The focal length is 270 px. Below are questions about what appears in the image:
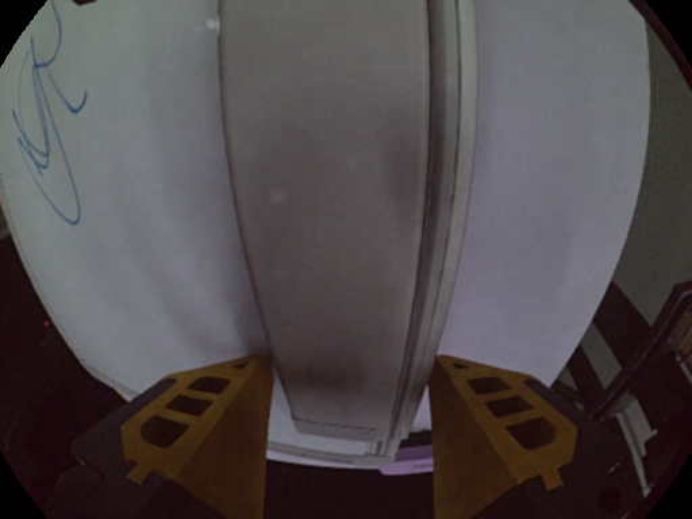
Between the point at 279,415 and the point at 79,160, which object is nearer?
the point at 79,160

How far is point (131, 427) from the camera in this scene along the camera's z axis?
0.036 m

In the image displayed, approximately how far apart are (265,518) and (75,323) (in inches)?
39.96

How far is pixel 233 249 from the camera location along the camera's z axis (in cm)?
7.0

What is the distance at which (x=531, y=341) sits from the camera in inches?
5.07

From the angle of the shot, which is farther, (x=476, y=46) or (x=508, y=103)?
(x=508, y=103)

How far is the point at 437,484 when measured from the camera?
61 mm

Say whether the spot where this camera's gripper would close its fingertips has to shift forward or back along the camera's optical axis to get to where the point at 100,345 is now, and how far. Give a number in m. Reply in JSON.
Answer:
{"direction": "forward", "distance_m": 0.039}

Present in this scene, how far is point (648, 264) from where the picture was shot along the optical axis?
0.688 meters

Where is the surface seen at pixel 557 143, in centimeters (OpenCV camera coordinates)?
(8.0, -4.4, 7.4)

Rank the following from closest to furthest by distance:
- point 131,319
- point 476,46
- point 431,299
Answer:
point 476,46
point 431,299
point 131,319

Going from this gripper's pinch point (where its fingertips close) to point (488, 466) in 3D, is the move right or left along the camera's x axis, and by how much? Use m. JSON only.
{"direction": "right", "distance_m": 0.026}

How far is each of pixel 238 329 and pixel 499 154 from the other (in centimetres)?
11.0

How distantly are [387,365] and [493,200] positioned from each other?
0.231 ft

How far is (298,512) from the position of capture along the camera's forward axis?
67.7cm

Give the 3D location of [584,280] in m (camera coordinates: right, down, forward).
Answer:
(0.125, 0.011, 0.104)

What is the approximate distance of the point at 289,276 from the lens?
6.2 centimetres

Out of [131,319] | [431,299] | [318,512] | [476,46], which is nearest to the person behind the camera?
[476,46]

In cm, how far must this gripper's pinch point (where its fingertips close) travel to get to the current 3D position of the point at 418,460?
15.8

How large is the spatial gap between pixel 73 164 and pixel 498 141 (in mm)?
159

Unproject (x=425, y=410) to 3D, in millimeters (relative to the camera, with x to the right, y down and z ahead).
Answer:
(58, 111, 173)

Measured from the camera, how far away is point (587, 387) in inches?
28.98

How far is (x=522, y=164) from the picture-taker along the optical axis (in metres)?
0.081

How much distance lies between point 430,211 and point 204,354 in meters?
0.103

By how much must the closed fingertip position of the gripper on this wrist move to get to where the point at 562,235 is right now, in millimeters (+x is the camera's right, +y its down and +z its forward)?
(94, -47, 3)

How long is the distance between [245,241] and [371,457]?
14.2 cm

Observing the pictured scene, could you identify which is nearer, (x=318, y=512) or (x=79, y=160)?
(x=79, y=160)
